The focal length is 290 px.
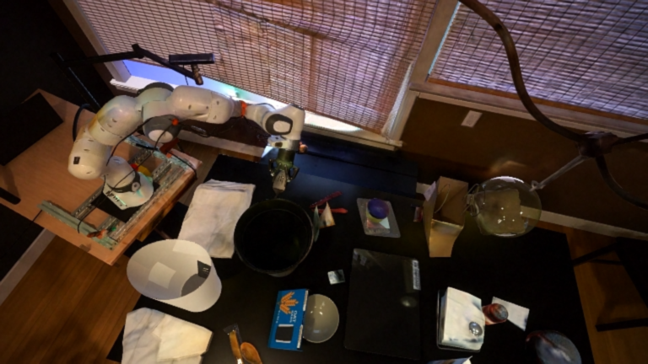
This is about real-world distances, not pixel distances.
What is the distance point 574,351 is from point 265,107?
58.32 inches

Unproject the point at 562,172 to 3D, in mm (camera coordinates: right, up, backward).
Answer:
(406, 17, -503)

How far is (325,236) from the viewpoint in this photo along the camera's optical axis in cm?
133.3

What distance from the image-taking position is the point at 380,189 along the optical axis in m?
1.846

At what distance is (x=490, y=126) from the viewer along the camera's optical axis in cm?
169.0

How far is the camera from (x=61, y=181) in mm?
1422

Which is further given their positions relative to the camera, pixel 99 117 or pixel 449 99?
pixel 449 99

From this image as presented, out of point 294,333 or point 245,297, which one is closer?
point 294,333

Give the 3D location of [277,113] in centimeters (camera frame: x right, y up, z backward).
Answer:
(-18.0, 26.4, -113.1)

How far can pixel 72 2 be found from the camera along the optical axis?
5.381ft

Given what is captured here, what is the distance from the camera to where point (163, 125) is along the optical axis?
3.032 feet

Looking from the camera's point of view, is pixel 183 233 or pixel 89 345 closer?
pixel 183 233

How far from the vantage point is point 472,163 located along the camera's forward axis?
1.967m

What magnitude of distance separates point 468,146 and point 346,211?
0.993m

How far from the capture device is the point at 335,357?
1.083m

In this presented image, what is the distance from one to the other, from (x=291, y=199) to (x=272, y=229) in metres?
0.225

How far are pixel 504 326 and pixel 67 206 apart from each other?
76.99 inches
